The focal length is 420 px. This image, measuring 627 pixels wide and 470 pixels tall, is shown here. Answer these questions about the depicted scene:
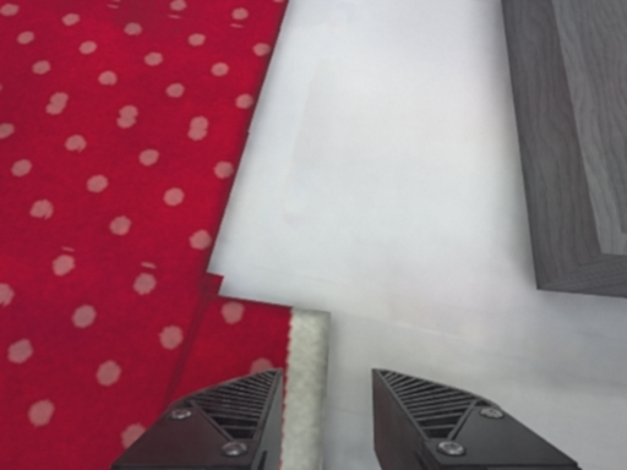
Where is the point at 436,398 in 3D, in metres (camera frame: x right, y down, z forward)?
(0.032, 0.042, 0.108)

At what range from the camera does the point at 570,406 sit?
15.8 centimetres

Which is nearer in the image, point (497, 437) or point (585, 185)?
point (497, 437)

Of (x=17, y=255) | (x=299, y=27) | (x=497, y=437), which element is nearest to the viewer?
(x=497, y=437)

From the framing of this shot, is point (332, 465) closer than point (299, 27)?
Yes

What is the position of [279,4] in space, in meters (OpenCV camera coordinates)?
(-0.019, -0.131, 0.238)

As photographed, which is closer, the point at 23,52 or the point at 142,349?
the point at 142,349

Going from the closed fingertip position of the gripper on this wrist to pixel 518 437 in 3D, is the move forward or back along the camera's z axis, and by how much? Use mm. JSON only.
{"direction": "back", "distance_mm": 58}

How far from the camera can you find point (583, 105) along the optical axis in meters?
0.16

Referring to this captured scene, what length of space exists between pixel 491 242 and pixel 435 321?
0.148ft

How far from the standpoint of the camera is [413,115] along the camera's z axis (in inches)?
8.39

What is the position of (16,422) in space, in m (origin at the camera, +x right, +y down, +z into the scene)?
(-0.106, 0.067, 0.151)

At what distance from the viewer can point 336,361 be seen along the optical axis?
165 millimetres

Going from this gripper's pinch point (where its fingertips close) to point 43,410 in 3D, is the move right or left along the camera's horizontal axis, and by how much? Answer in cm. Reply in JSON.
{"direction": "left", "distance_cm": 10.2}

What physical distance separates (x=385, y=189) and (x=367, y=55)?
0.08 meters

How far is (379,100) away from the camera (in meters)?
0.22

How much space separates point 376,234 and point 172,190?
9.4 cm

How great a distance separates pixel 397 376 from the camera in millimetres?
130

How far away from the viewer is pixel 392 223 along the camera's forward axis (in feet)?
0.62

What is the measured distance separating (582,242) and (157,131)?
0.18m

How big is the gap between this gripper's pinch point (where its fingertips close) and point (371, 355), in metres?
0.03

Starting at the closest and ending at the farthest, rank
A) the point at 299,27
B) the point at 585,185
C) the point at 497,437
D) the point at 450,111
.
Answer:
the point at 497,437 → the point at 585,185 → the point at 450,111 → the point at 299,27

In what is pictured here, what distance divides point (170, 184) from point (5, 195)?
73 millimetres

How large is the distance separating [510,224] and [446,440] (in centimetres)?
13.2

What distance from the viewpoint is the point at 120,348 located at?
0.16 meters

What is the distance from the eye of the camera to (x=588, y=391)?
0.16 meters

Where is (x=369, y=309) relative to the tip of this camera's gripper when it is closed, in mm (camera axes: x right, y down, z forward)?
(18, -26, 33)
